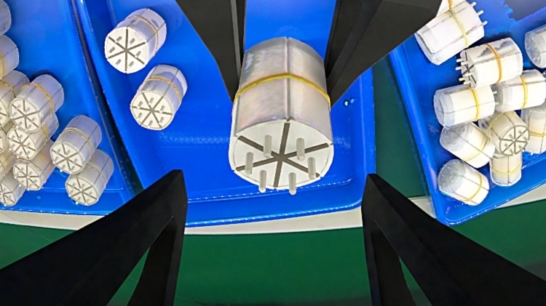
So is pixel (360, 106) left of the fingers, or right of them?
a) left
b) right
b
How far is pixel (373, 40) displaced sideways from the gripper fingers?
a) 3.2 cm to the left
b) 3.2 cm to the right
b
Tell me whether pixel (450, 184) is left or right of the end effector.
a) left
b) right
b
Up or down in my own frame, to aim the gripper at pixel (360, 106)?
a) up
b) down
b
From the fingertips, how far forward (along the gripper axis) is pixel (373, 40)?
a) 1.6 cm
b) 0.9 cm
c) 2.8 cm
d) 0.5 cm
c
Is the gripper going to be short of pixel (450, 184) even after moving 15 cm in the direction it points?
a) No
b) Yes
b
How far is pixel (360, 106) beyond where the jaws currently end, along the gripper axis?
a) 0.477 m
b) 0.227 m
b
